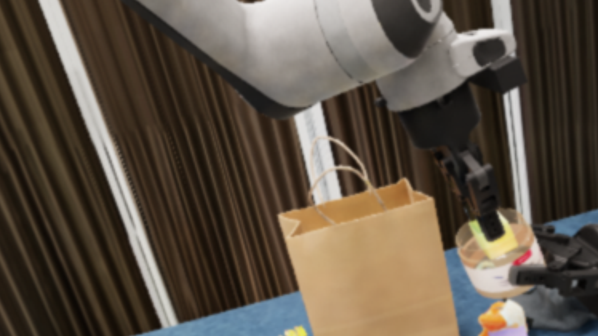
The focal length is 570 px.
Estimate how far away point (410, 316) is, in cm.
82.4
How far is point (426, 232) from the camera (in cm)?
78.6
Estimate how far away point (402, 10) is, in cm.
41.7
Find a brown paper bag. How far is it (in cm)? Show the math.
Position in the image: (365, 277)
Edge pixels: (294, 272), (439, 231)
Span in pixels = √((439 - 294)² + (272 - 231)²) = 151 px
Actual span ≈ 20.8 cm
Depth = focal length × actual span / span in pixels = 570 × 20.8 / 151 = 78.5 cm
